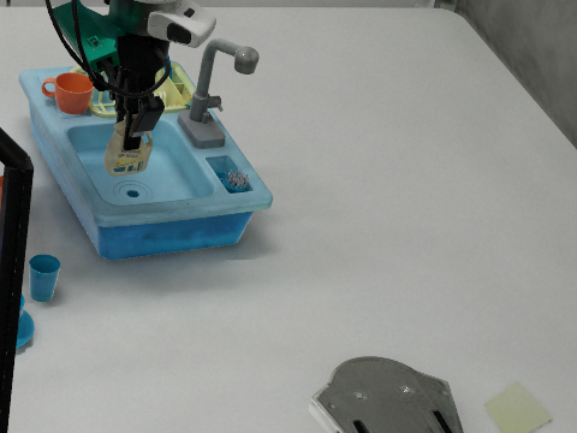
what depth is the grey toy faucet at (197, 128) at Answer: ~2.02 metres
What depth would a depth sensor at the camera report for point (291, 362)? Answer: ~1.81 metres
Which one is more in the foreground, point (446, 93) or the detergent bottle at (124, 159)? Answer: the detergent bottle at (124, 159)
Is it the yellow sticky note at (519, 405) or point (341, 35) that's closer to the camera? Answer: the yellow sticky note at (519, 405)
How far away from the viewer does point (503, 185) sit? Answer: ~2.27 metres
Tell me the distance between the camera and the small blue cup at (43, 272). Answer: ~1.82 metres
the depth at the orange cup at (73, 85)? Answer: ~2.03 metres
